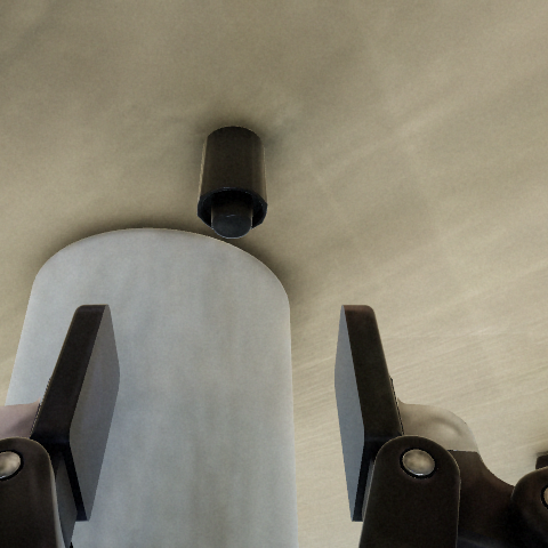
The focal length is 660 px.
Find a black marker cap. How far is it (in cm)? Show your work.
Position in the image: (223, 172)
Opposite edges: (232, 125), (232, 238)
Span in the image = 238 − 125 = 113 px
True span ≈ 3.0 cm
Depth = focal length × true span ÷ span in the image = 660 × 3.0 ÷ 113 = 17.5 cm
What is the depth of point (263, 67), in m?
0.16
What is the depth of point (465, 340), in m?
0.26
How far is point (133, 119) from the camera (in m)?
0.17
